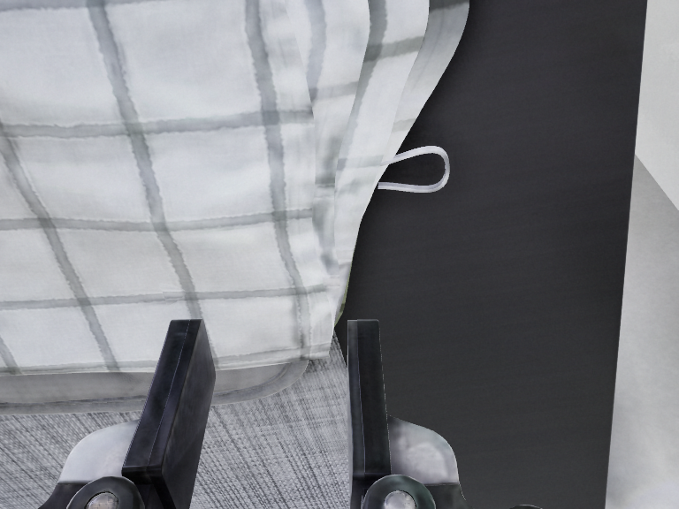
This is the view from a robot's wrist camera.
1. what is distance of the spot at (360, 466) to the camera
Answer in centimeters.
Looks like 10.2 cm.
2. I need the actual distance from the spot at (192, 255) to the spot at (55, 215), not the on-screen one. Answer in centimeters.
My estimate is 4.3 cm.
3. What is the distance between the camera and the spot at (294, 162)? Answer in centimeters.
I'd say 17.3 cm.
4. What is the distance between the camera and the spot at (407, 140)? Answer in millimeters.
I'd say 186 mm.
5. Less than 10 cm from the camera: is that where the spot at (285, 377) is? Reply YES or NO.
NO.
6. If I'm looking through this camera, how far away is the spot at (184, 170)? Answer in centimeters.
Estimated at 17.3 cm.
